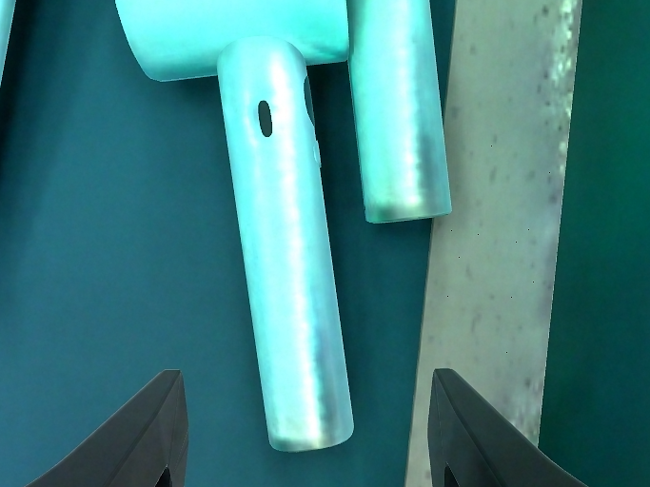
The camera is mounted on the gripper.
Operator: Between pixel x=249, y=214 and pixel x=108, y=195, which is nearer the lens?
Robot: pixel x=249, y=214
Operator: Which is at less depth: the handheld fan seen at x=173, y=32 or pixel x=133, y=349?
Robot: handheld fan seen at x=173, y=32
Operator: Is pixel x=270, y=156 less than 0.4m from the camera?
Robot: Yes.
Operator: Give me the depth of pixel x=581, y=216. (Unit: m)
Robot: 0.216
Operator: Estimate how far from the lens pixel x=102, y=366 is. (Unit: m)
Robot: 0.213
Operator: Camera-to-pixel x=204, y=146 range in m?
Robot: 0.216
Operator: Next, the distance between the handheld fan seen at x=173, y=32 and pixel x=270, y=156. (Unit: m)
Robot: 0.036
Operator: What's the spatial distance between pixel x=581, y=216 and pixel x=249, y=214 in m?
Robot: 0.100
